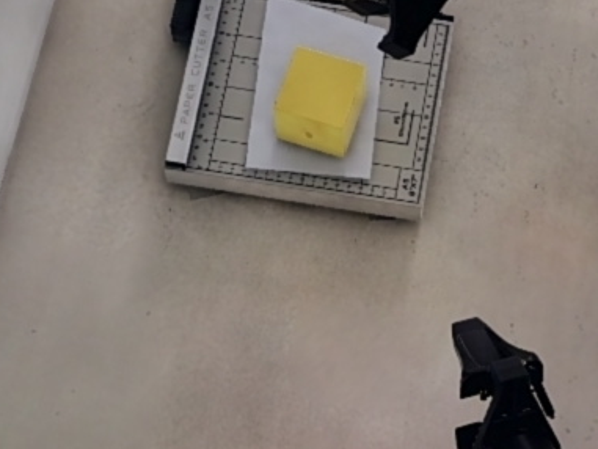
the grey paper cutter at x=212, y=5 z distance from camera (feet): 5.6
the yellow cube at x=324, y=107 distance from the grey paper cutter at x=212, y=5 (feet): 0.5
the spot at x=581, y=162 distance from viewpoint (feet): 5.5
the spot at x=294, y=184 to the spot at x=488, y=58 straight line (feet): 0.7
d(the spot at x=7, y=415, the spot at x=581, y=162) (feet): 1.8
the yellow cube at x=324, y=107 depth (feet): 5.2
estimated depth of the spot at x=294, y=184 (feet): 5.4
measured depth of the spot at x=7, y=415 (feet): 5.3
